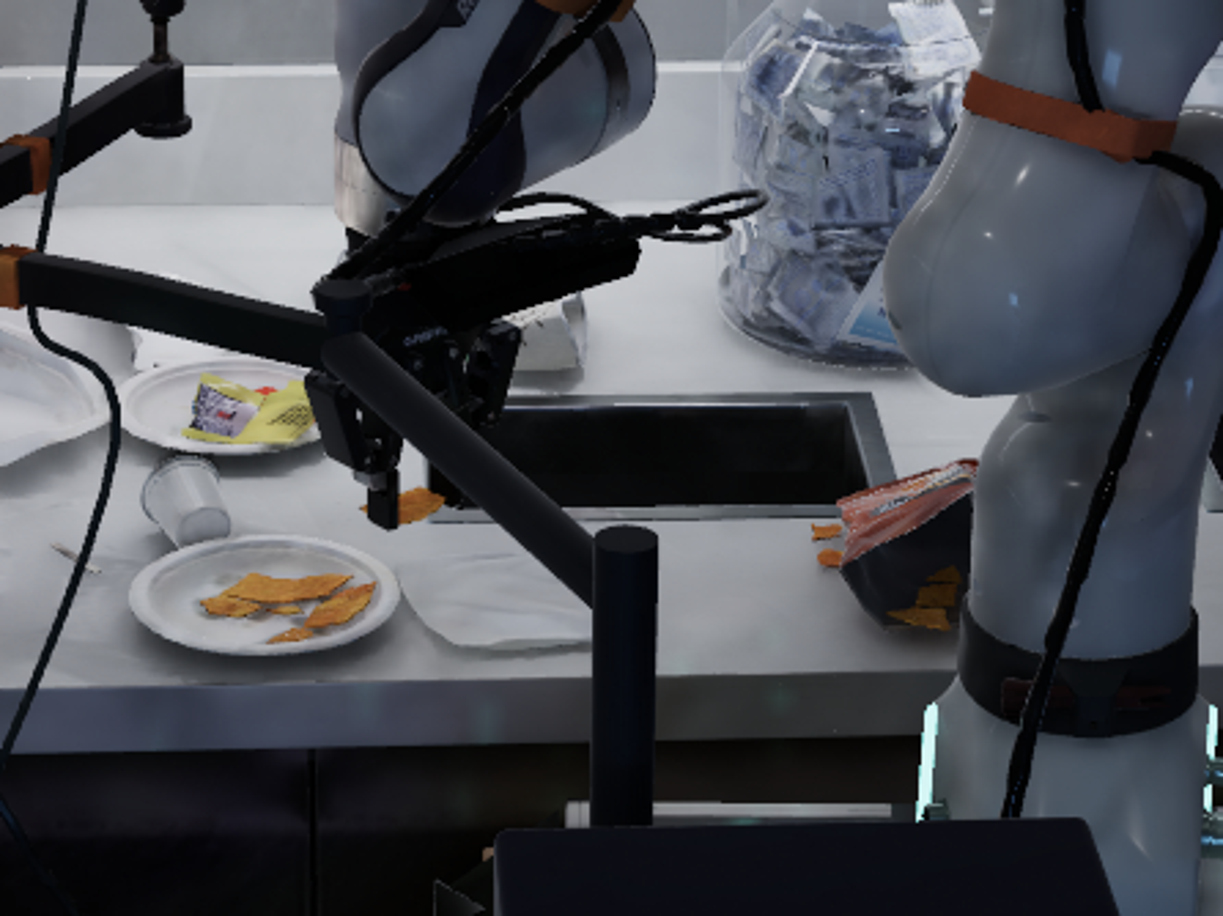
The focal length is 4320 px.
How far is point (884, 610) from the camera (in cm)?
247.8
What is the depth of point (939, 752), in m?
2.178
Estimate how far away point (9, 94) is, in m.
3.013
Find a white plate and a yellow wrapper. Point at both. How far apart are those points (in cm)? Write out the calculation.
White plate: at (168, 601), depth ≈ 246.0 cm
Yellow wrapper: at (283, 412), depth ≈ 267.1 cm
Difference across the image ≈ 11.6 cm
Depth difference = 267.1 - 246.0 = 21.1 cm
Straight-line distance = √(difference across the image² + depth difference²) = √(11.6² + 21.1²) = 24.1 cm
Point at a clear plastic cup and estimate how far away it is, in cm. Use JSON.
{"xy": [201, 516], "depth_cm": 251.8}
